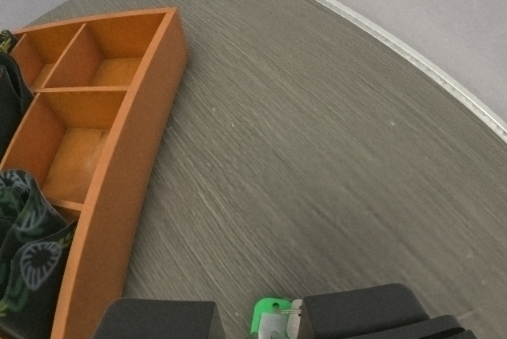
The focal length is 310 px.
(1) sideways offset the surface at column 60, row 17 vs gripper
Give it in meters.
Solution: left 0.267 meters
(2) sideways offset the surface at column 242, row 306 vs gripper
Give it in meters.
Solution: left 0.011 meters
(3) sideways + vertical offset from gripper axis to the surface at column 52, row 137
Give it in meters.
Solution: left 0.160 meters and up 0.081 meters
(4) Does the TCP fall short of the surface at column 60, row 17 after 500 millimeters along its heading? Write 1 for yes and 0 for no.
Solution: 0
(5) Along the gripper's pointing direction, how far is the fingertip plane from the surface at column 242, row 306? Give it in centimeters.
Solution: 2.0 centimeters
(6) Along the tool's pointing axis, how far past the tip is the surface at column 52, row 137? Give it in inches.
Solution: 3.8 inches
